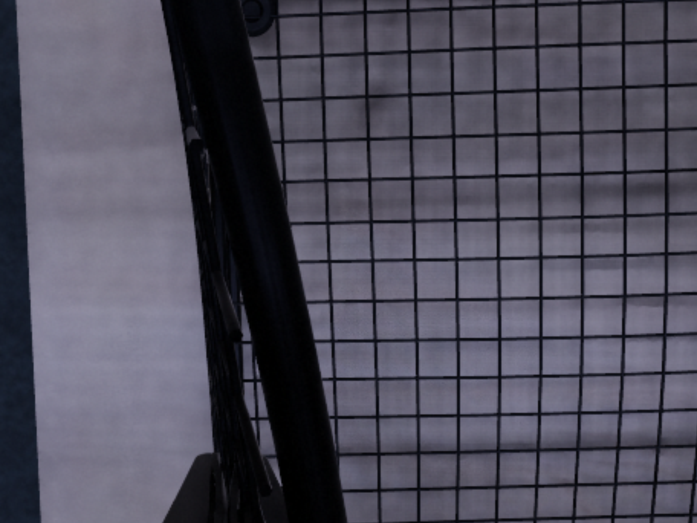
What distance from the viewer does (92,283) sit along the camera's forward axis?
0.649 feet

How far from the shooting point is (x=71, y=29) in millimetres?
175

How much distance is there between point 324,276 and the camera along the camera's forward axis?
212mm

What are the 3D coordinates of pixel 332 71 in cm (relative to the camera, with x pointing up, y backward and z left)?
(6.0, -19.5, 0.6)

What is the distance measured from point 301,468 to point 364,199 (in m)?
0.164

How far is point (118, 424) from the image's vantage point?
0.697 ft

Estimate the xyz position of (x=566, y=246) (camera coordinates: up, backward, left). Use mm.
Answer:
(7, -225, -67)

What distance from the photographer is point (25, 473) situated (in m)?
0.851

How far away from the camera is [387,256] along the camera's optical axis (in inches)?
8.43

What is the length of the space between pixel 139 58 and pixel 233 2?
0.534ft

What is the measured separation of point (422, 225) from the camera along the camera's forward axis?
214mm

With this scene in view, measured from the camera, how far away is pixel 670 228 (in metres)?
0.230

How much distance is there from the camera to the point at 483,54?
0.202m

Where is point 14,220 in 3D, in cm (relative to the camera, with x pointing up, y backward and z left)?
(5.1, -75.7, 43.2)
